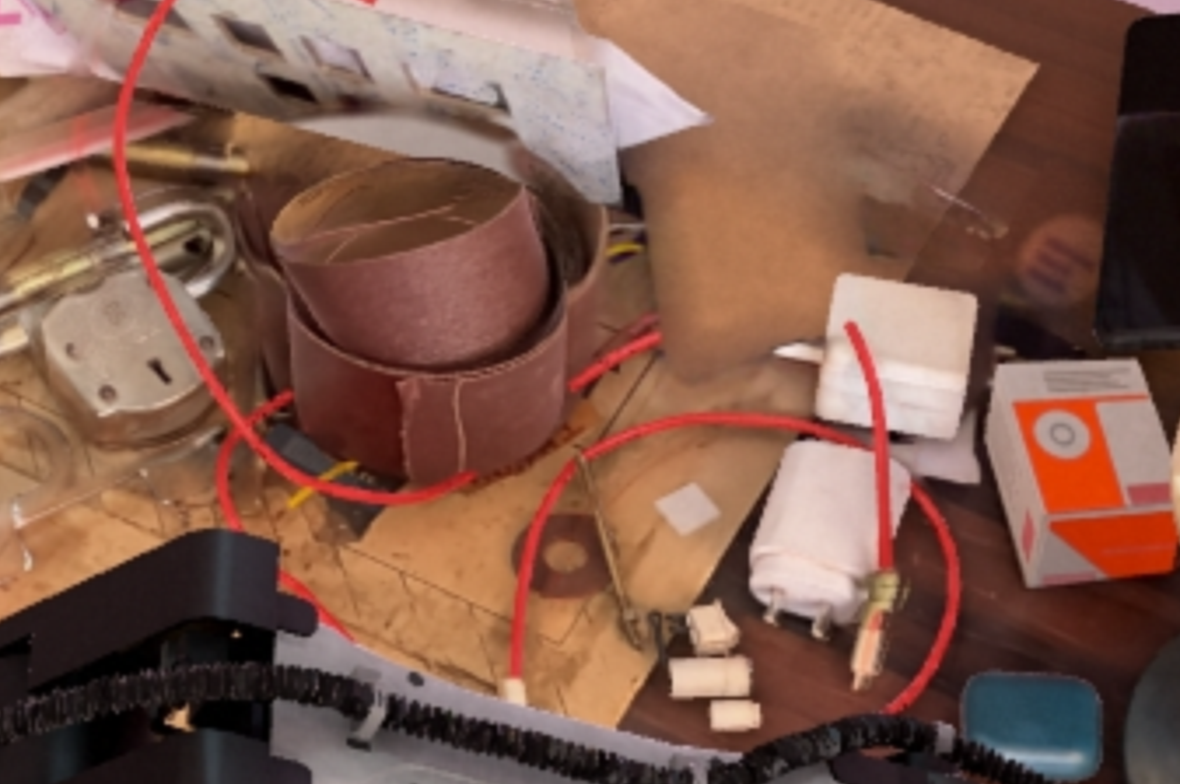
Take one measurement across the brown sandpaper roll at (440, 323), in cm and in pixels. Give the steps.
Actual span: about 10.9 cm
Opposite edges: (290, 346), (566, 304)
Span in pixels = sqrt((566 - 290)^2 + (346 - 304)^2) = 279 px
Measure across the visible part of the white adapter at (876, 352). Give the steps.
Actual span: about 5.6 cm
Opposite edges: (826, 344), (969, 368)
Span in pixels = sqrt((969 - 826)^2 + (368 - 344)^2) = 145 px
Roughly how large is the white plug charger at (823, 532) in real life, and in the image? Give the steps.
Actual span: about 7.0 cm
Opposite edges: (798, 614), (849, 448)
Span in pixels = sqrt((849 - 798)^2 + (614 - 448)^2) = 174 px
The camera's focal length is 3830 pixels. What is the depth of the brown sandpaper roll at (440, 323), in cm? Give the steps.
Depth = focal length * actual span / span in pixels = 3830 * 10.9 / 279 = 149.6 cm
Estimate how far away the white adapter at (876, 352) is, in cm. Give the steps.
Depth = focal length * actual span / span in pixels = 3830 * 5.6 / 145 = 147.9 cm
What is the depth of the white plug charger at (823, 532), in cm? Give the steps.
Depth = focal length * actual span / span in pixels = 3830 * 7.0 / 174 = 154.1 cm
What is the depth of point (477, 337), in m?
1.47
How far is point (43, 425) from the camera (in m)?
1.56
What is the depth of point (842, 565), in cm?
145.8
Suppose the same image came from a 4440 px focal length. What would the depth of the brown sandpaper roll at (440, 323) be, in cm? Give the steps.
Depth = focal length * actual span / span in pixels = 4440 * 10.9 / 279 = 173.5 cm
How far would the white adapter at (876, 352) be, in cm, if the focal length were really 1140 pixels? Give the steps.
Depth = focal length * actual span / span in pixels = 1140 * 5.6 / 145 = 44.0 cm
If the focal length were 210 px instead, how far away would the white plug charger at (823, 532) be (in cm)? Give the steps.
Depth = focal length * actual span / span in pixels = 210 * 7.0 / 174 = 8.4 cm
